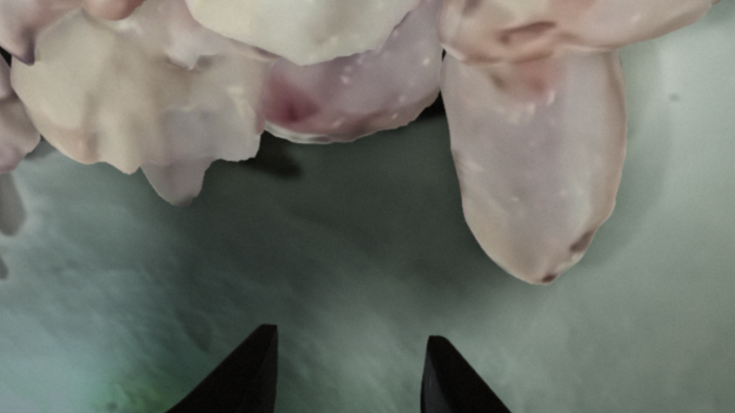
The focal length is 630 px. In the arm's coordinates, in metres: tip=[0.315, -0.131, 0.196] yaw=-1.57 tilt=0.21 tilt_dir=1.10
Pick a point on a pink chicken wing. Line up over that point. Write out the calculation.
Pink chicken wing: pixel (544, 125)
Spot straight below the gripper: (419, 165)
Offset right in the picture ≈ 0.035 m
Offset up in the picture ≈ 0.024 m
Picture right, in the arm's axes = (cos(yaw), sin(yaw)) = (cos(-1.57), sin(-1.57)) = (0.001, -1.000)
Picture up, in the arm's axes = (-sin(yaw), cos(yaw)) = (1.000, 0.001)
Move = offset right × picture right + offset up × picture up = 0.035 × (0.001, -1.000) + 0.024 × (1.000, 0.001) = (0.024, -0.035) m
Target = tip + move = (0.315, -0.131) + (0.024, -0.035) = (0.339, -0.166) m
Length of the move = √(0.024² + (-0.035)²) = 0.042 m
Lined up before moving (within 0.02 m)? 0.042 ≥ 0.02, so no
